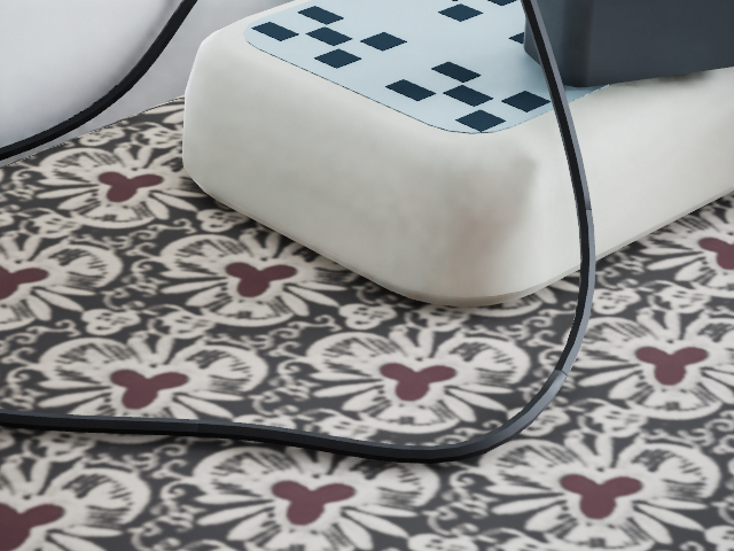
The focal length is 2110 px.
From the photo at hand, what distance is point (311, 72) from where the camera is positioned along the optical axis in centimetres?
45.2

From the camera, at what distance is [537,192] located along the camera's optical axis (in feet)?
1.40

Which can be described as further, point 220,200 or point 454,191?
point 220,200

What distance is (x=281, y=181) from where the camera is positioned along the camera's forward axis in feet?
1.48

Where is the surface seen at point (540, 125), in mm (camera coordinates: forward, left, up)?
(432, -36, 31)

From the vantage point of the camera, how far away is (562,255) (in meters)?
0.44

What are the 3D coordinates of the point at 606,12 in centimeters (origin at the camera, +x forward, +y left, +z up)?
(44.0, -5.0, 5.5)

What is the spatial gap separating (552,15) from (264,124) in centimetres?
6.5

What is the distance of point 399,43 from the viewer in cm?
46.6

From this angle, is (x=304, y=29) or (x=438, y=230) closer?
(x=438, y=230)

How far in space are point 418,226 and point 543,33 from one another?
0.05 m

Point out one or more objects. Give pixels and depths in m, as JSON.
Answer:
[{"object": "black charging cable", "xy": [411, 456], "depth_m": 0.383}]

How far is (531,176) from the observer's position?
0.42 metres

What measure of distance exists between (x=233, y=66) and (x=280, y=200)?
32 millimetres

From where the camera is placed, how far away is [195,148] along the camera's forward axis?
46.9cm

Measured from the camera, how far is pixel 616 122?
1.450 ft

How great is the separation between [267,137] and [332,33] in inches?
1.33
